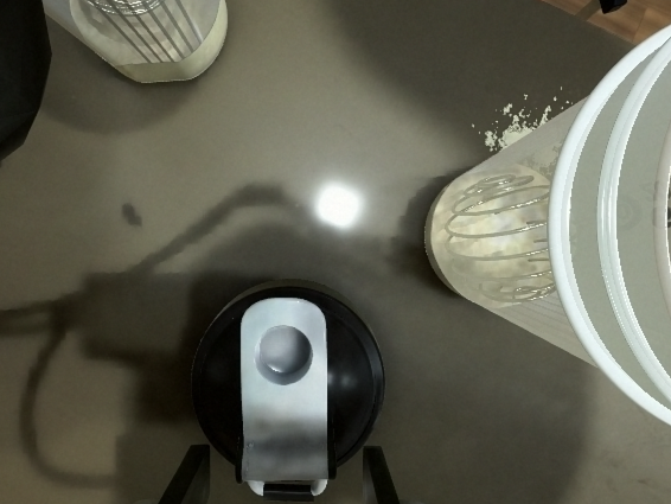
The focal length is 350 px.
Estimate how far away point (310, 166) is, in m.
0.185
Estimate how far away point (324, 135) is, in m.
0.185
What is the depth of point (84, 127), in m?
0.184
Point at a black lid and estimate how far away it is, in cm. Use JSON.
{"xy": [319, 399], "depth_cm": 13.6}
